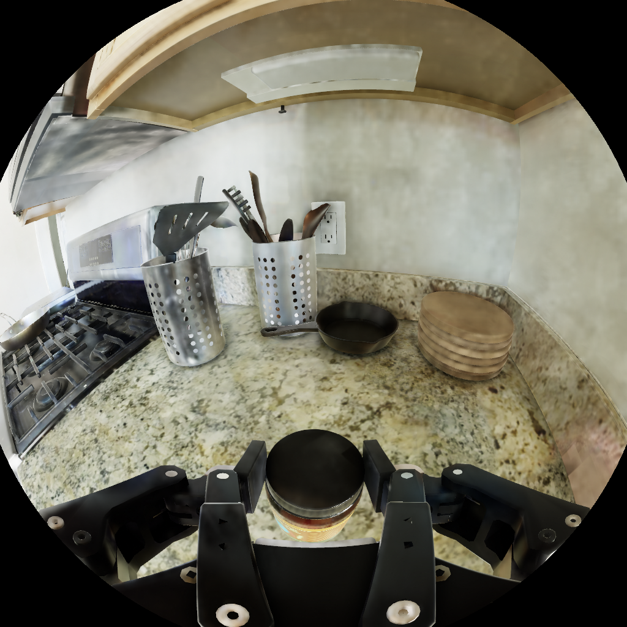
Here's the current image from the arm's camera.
Now find how far point 153,394 is from the black slotted spatula seen at 165,242. Tell me briefly.
It's about 231mm.
Camera-to-black slotted spatula seen at 165,242 range? Tell me briefly.
It's 242mm away.
Check whether the distance from the camera to the silver utensil holder seen at 193,348 exceeds 200mm.
yep
